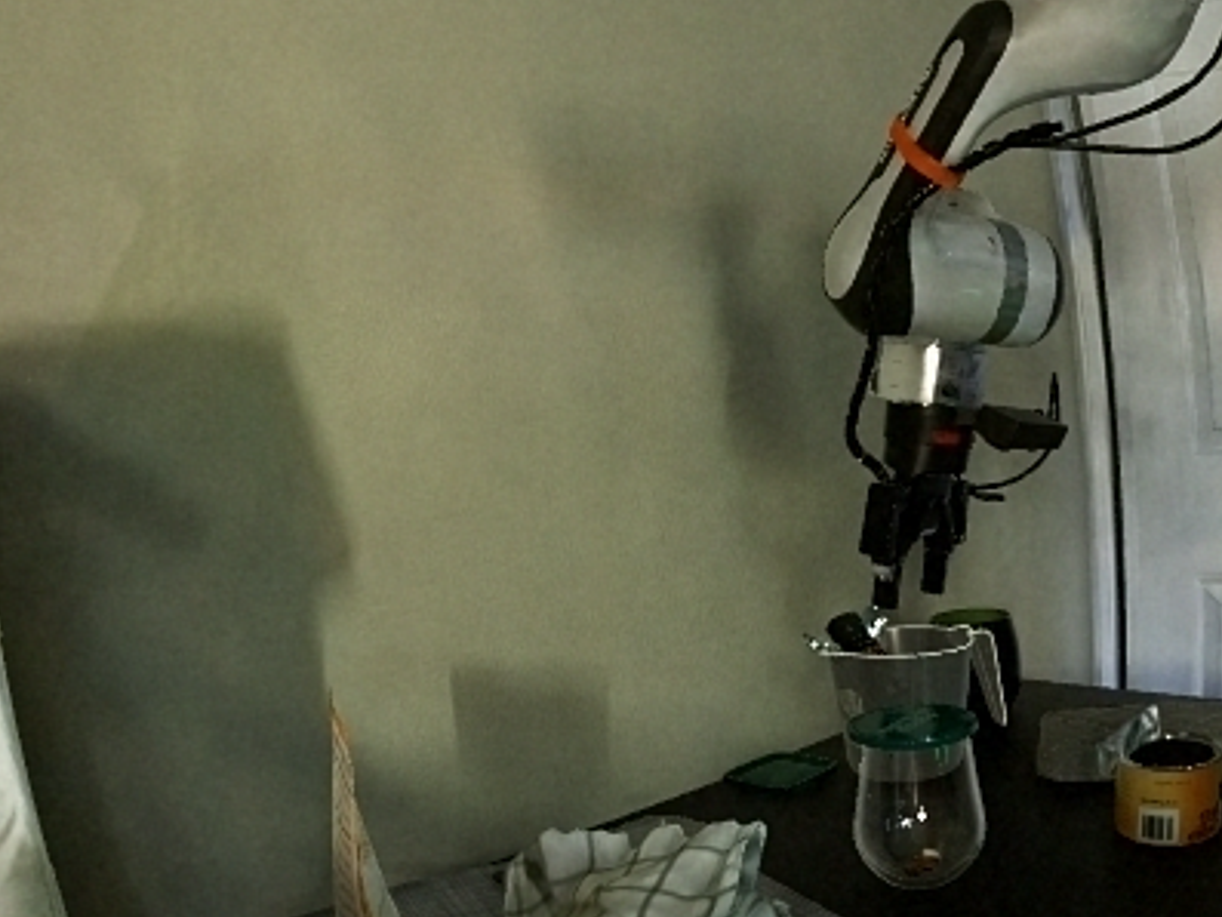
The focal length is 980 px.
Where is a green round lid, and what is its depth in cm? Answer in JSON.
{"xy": [937, 727], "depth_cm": 61.7}
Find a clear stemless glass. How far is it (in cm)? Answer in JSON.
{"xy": [928, 813], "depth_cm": 60.3}
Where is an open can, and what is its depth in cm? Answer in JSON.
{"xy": [1174, 807], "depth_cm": 62.6}
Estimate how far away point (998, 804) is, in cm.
76.5
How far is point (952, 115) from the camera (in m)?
0.557
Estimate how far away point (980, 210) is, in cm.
70.4
